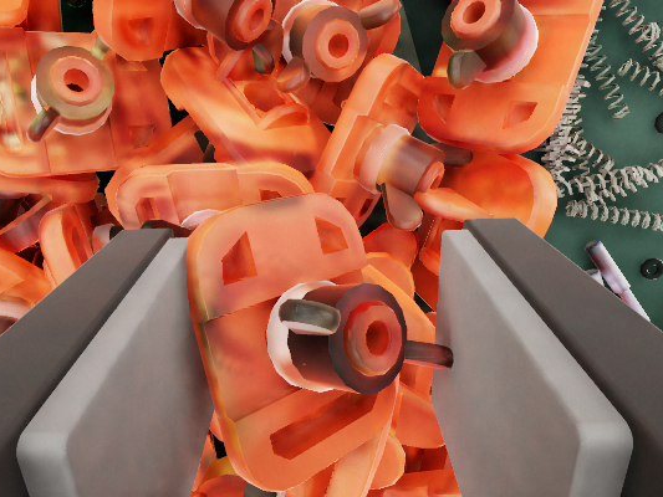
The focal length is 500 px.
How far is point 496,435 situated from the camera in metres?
0.046

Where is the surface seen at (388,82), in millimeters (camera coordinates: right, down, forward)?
(10, -29, 87)

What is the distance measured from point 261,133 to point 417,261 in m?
0.046

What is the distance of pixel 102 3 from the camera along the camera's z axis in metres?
0.074

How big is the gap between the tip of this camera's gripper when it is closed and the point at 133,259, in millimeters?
26

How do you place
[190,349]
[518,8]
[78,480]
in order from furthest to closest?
1. [518,8]
2. [190,349]
3. [78,480]

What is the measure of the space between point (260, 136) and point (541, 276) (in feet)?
0.182

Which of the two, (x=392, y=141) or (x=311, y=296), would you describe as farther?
(x=392, y=141)

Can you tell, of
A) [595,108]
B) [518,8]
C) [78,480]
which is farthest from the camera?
[595,108]

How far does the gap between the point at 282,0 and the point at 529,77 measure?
0.154 feet

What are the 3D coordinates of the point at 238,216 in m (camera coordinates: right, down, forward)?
(-0.012, -0.004, 0.061)

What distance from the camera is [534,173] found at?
89mm

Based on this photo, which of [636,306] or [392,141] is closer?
[392,141]

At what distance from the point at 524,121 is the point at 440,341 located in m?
0.046

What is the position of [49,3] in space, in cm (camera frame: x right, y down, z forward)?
(-5.6, -4.9, 9.6)

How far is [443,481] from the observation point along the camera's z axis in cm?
8.8

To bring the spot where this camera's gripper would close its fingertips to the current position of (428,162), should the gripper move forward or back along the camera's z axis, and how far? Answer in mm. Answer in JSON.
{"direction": "forward", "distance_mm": 23}

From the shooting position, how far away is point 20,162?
0.295 ft

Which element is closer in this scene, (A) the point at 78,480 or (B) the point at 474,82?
(A) the point at 78,480

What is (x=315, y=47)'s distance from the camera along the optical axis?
0.086 meters

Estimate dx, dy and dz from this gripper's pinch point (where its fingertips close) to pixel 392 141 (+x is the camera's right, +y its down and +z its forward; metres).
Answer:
(0.013, -0.030, 0.025)

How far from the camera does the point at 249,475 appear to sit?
0.192 ft

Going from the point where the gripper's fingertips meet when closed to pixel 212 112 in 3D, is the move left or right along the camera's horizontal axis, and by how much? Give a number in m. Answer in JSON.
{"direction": "left", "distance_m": 0.019}

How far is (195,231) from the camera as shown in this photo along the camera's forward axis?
60mm

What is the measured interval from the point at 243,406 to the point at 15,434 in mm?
33

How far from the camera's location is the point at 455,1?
8.8 centimetres

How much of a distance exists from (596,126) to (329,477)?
0.304ft
